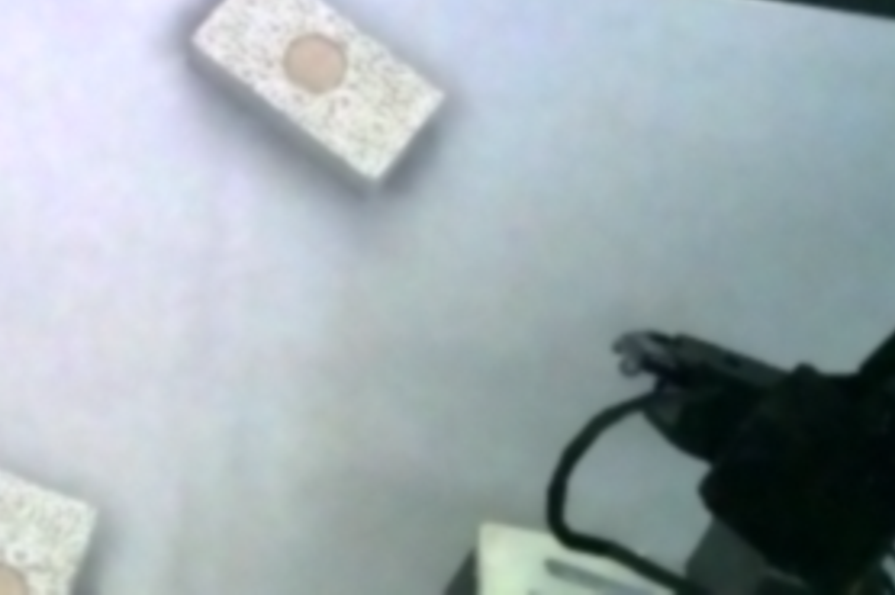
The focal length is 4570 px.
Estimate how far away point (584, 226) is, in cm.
137.7
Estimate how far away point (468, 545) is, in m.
1.338
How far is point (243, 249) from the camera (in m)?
1.371
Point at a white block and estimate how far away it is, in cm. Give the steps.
Pixel: (252, 30)
Opposite edges: (219, 6), (408, 151)
Apparent size = sqrt((408 - 219)^2 + (151 - 6)^2) = 238 px
Real size: about 7.2 cm
Distance = focal length * real size / apparent size = 4570 * 7.2 / 238 = 138.3 cm
